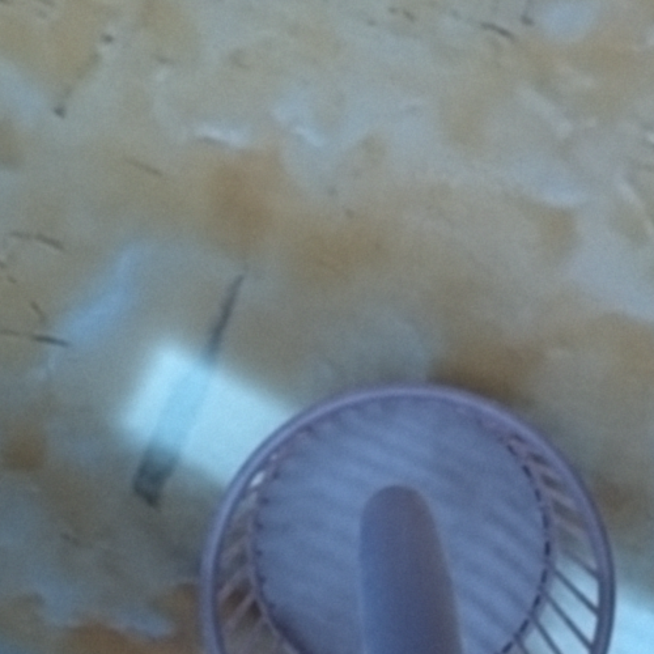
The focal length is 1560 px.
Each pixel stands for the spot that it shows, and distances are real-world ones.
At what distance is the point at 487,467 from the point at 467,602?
0.111ft

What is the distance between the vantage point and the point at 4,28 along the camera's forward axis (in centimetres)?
40.7

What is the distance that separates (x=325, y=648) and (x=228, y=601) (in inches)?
1.07

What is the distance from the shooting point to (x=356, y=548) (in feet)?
1.29

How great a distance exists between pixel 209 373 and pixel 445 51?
0.339 feet

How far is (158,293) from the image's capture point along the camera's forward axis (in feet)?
1.32

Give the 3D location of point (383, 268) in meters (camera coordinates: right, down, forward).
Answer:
(0.015, -0.015, 0.400)

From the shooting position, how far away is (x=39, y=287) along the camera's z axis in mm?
403

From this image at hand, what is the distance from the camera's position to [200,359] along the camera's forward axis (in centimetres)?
40.1

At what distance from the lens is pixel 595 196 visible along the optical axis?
1.309 feet

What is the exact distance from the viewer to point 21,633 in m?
0.40

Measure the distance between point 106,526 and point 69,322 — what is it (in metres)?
0.05

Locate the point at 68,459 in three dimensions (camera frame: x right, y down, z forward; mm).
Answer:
(-66, 34, 401)

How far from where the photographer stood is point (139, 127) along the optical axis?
0.40 m
